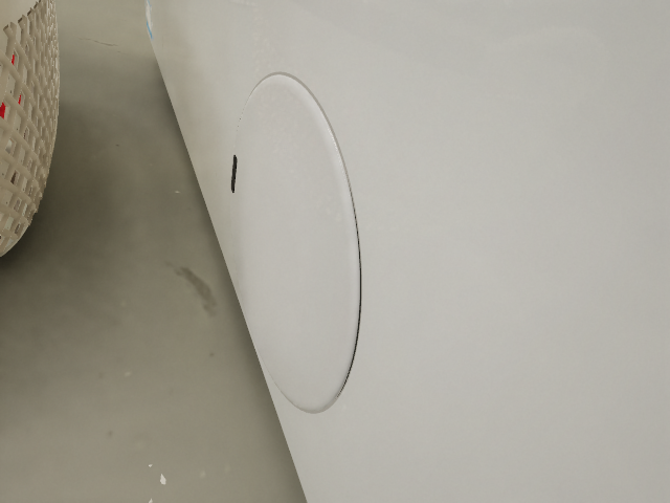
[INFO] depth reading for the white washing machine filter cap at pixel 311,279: 3.6 inches
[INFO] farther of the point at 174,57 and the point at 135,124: the point at 135,124
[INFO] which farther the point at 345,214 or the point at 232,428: the point at 232,428
